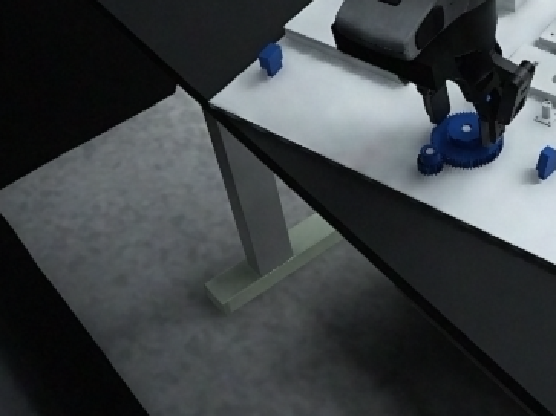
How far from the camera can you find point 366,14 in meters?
0.693

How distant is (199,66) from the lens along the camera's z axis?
40.14 inches

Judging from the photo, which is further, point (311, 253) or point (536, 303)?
point (311, 253)

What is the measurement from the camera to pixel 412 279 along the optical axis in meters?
0.797

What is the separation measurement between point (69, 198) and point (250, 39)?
1.339m

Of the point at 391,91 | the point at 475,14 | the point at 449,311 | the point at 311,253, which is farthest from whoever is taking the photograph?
the point at 311,253

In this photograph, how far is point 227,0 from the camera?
1088 mm

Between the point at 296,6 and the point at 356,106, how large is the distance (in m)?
0.182

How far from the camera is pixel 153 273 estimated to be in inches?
82.92

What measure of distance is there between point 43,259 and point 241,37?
1.261 meters

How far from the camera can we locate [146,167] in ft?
7.615

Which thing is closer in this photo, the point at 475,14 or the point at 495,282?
the point at 475,14

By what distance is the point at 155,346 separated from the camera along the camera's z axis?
1981 millimetres

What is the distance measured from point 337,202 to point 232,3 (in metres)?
0.321

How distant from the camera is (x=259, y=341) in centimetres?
194.6

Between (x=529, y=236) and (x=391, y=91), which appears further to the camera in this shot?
(x=391, y=91)

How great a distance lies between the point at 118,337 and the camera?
2.011m

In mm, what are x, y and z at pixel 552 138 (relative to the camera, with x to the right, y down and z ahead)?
(237, -60, 864)

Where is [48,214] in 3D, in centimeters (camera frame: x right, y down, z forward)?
(-50.1, 1.4, 227.0)

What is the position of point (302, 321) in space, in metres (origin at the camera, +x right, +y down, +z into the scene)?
(0.048, 0.218, 1.960)

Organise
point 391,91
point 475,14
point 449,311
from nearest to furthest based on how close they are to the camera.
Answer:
point 475,14, point 449,311, point 391,91

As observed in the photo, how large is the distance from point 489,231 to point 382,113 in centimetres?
17.1

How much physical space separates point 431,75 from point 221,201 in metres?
1.538
